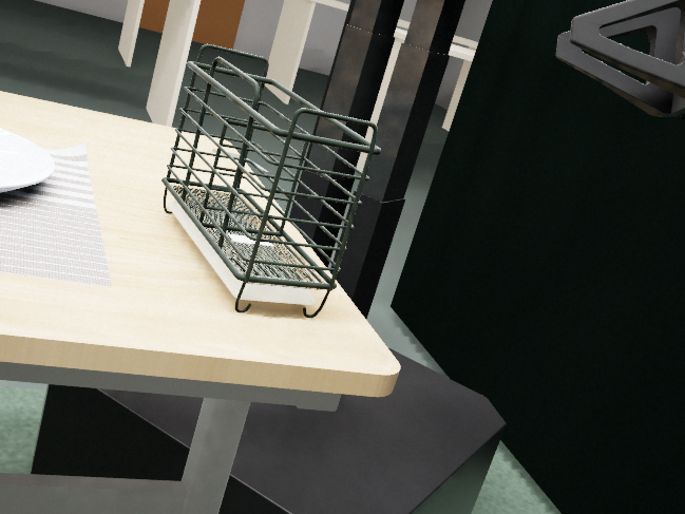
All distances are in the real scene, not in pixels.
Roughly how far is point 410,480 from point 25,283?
81.7 cm

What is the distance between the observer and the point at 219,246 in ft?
1.977

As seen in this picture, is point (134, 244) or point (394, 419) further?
point (394, 419)

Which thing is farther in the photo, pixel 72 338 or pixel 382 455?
pixel 382 455

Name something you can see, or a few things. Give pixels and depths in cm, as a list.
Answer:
- black wire basket (253, 259): 55.7 cm

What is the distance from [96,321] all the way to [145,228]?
0.612ft

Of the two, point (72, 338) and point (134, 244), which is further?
point (134, 244)

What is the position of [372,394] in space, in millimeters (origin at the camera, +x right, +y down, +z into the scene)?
(19, 90, 558)

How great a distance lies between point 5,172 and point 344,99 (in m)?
0.646

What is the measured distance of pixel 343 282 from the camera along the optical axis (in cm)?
129.3

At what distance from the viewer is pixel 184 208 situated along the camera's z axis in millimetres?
663

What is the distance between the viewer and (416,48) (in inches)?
46.69

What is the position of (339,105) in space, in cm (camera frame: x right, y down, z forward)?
(-0.5, -22.6, 125.8)

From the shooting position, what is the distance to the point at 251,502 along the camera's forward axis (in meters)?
1.099

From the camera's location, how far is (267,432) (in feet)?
4.054

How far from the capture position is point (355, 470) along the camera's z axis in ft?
3.966

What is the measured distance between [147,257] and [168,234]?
0.199 feet

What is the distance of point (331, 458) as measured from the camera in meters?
1.220
